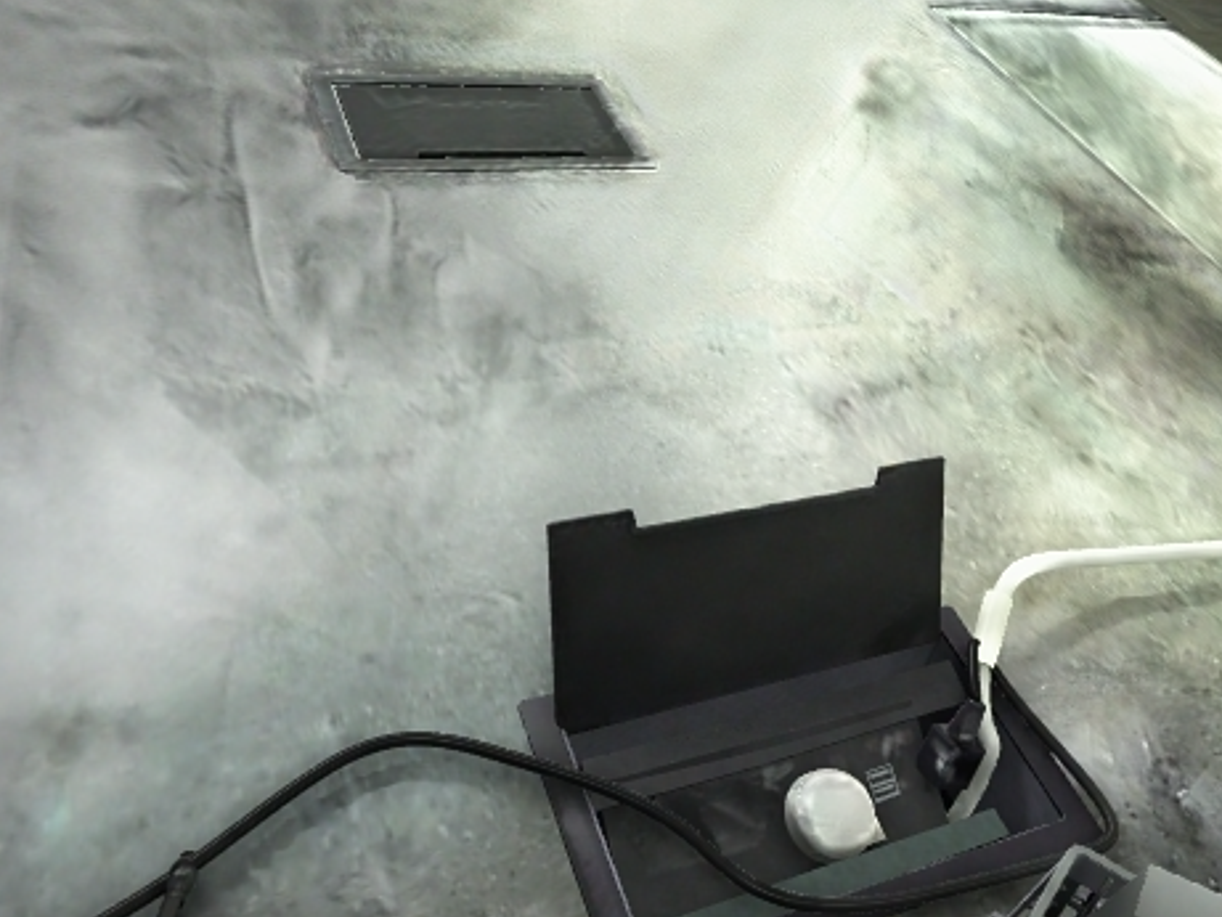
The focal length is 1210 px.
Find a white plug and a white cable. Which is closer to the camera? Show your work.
White plug: pixel (825, 799), depth ~ 51.8 cm
White cable: pixel (998, 610), depth ~ 59.1 cm
Compare the depths: 51.8 < 59.1
Closer: white plug
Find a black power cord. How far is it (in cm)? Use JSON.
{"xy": [168, 886], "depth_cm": 41.7}
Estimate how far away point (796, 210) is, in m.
0.90
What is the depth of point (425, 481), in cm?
60.7
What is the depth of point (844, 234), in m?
0.89
